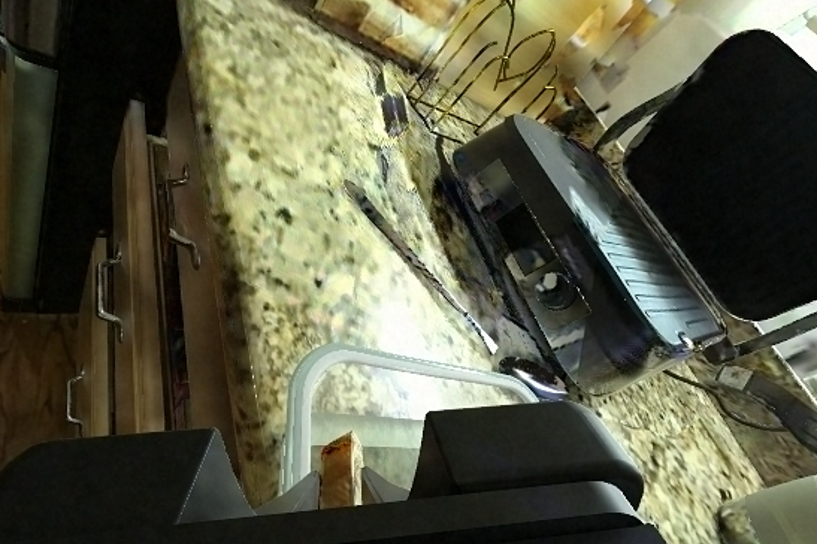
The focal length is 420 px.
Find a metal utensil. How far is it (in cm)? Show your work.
Location: (354, 195)
Edge pixels: (344, 181), (494, 351)
Span in pixels = sqrt((494 - 344)^2 + (351 - 181)^2) = 227 px
Physical span ≈ 18.7 cm
Depth = focal length * physical span / span in pixels = 420 * 18.7 / 227 = 34.6 cm
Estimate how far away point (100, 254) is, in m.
0.716
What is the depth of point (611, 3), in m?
0.634
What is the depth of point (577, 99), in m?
0.746
